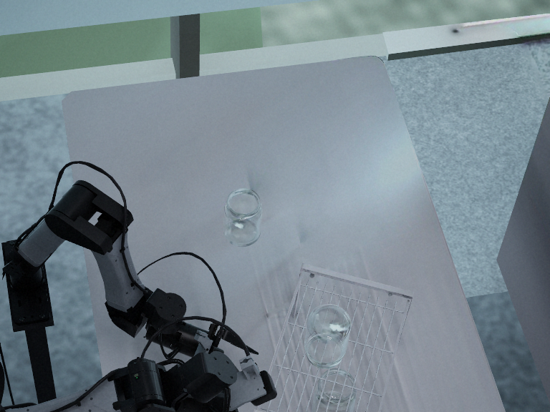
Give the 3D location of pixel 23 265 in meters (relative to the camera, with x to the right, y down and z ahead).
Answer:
(-0.479, 0.114, 2.528)

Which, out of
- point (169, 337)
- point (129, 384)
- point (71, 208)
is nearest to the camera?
point (129, 384)

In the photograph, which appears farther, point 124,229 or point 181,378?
point 124,229

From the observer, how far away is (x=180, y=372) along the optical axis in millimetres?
1975

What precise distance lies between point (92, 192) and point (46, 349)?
62.3 cm

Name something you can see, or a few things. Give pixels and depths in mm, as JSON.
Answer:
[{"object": "metal wire shelf", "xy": [327, 274], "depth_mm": 2513}, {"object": "clear glass jar", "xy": [243, 207], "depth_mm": 2767}]

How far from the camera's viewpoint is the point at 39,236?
2433 millimetres

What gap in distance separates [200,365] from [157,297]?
470 millimetres

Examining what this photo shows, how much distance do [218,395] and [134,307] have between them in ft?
1.50

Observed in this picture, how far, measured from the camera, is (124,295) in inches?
94.96

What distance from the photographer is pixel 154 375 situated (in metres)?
1.97

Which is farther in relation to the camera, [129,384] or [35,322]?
[35,322]

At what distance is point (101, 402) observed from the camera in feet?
6.38

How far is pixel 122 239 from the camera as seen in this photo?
233.1cm

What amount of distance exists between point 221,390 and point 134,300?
19.87 inches

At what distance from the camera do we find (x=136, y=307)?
246.4 cm

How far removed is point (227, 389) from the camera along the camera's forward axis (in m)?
2.06

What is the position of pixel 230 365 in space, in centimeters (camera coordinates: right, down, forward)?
(-6.6, 24.0, 199.6)
